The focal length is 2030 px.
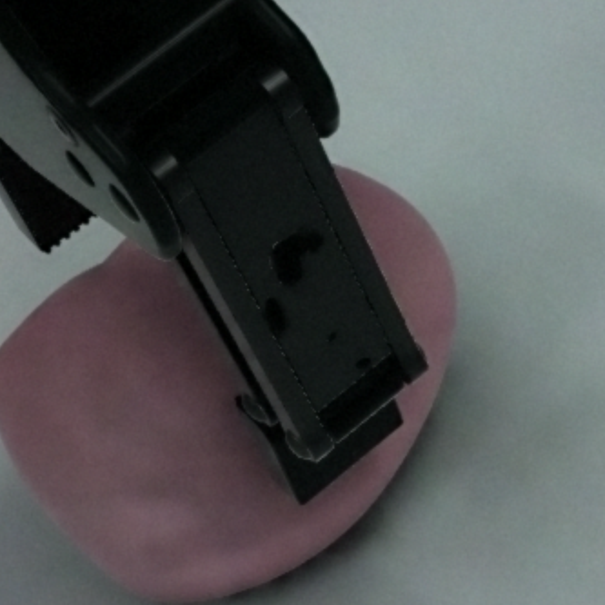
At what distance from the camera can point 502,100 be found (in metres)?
0.38

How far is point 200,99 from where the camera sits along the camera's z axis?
0.22m

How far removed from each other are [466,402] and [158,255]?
100 millimetres

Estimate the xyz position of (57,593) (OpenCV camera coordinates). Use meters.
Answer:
(-0.039, 0.046, 0.319)

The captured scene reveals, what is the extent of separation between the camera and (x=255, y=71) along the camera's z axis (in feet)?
0.71

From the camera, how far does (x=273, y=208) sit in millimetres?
221

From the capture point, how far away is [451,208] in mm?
354

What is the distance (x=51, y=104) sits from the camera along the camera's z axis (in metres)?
0.21

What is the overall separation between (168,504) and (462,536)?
0.04 metres

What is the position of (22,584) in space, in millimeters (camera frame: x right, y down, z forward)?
(-45, 45, 325)

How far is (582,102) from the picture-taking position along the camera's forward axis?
0.36 m

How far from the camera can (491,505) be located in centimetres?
28.5

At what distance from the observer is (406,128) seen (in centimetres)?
38.4

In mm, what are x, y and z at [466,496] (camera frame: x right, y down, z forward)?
(23, 28, 289)

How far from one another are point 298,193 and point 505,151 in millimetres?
143
